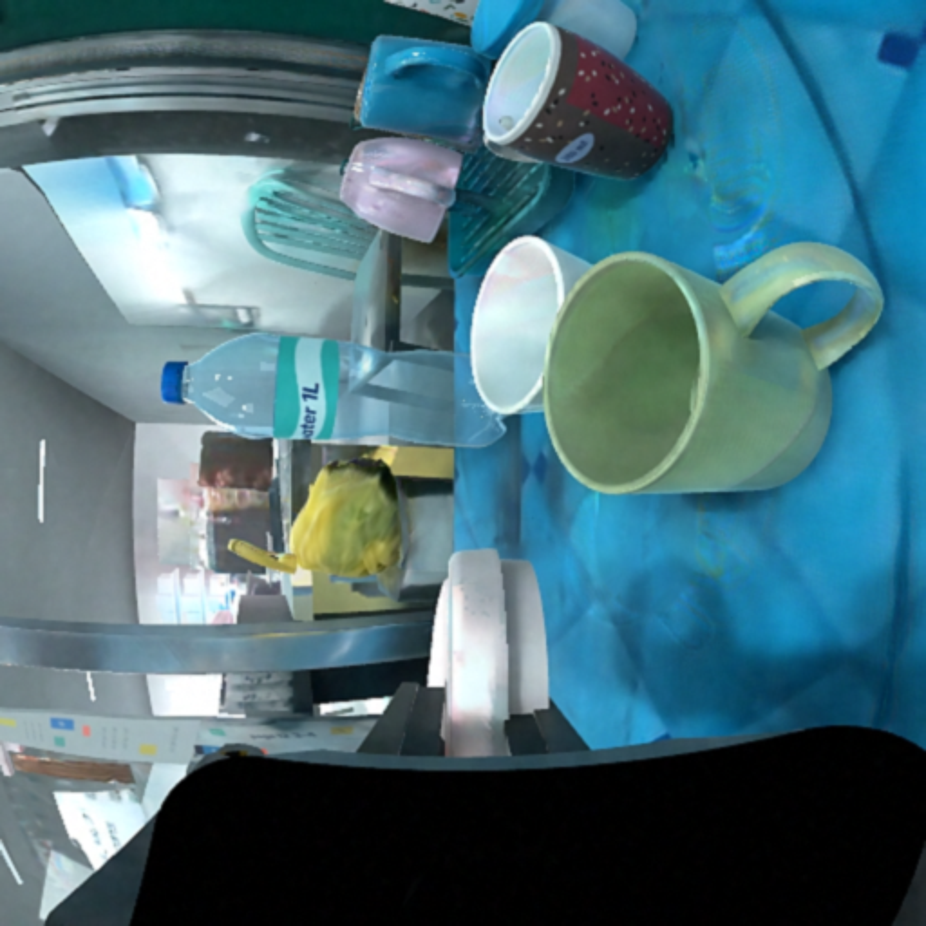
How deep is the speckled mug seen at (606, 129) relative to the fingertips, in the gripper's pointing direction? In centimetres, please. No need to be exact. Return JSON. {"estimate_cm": 5}
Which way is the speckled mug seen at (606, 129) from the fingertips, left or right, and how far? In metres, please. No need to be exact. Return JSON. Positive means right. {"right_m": 0.07}
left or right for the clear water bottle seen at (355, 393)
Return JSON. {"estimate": "left"}
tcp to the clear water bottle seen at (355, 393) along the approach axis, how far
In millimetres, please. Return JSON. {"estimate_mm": 183}
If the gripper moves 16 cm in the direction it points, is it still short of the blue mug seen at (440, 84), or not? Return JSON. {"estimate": false}
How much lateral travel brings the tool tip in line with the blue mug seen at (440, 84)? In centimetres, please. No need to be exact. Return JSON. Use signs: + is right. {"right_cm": -2}
